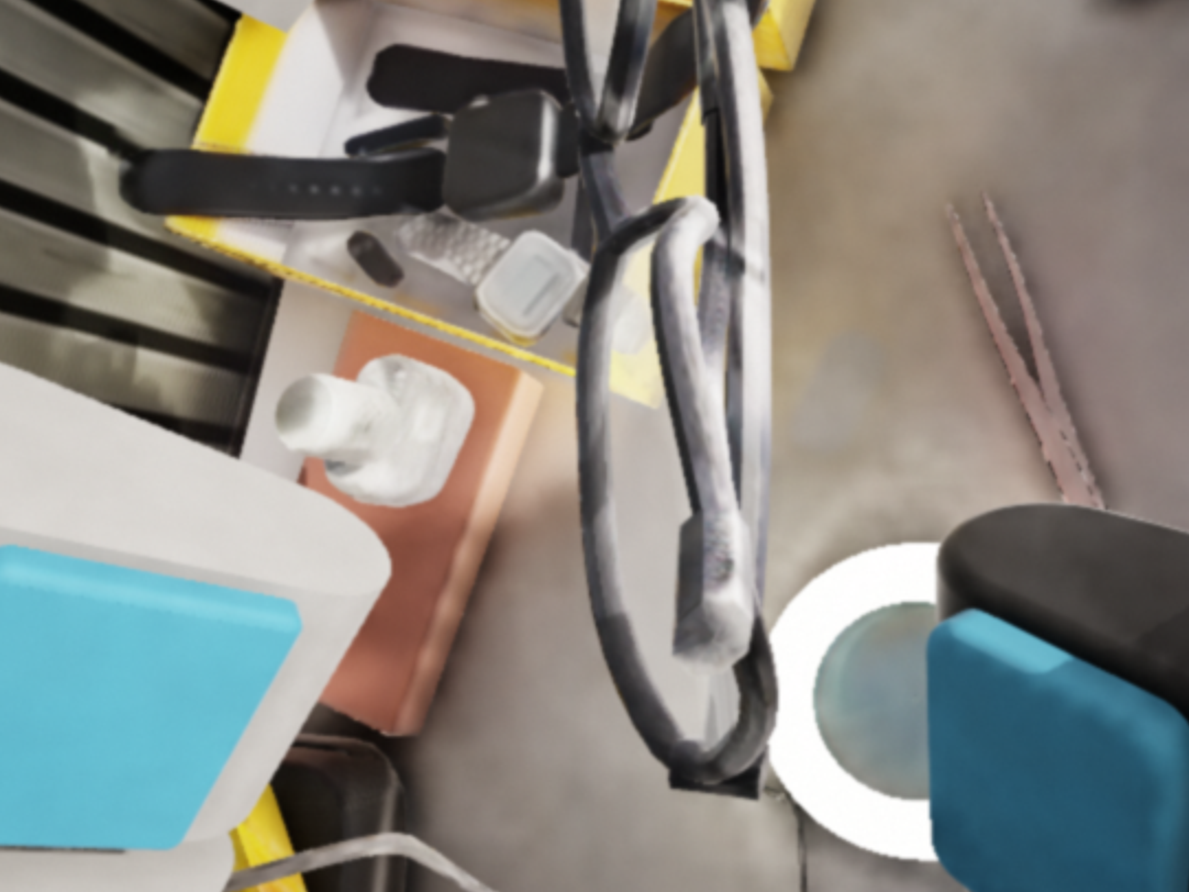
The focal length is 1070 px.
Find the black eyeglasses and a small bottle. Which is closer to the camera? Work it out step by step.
Black eyeglasses: at (649, 587), depth: about 11.0 cm
Small bottle: at (416, 449), depth: about 29.1 cm
Comparison: 11.0 < 29.1
Answer: black eyeglasses
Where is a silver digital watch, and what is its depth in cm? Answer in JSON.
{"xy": [513, 293], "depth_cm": 29.8}
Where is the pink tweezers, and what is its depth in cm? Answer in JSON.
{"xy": [1045, 405], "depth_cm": 28.6}
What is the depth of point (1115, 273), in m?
0.287
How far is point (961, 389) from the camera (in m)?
0.296
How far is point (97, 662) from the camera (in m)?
0.064
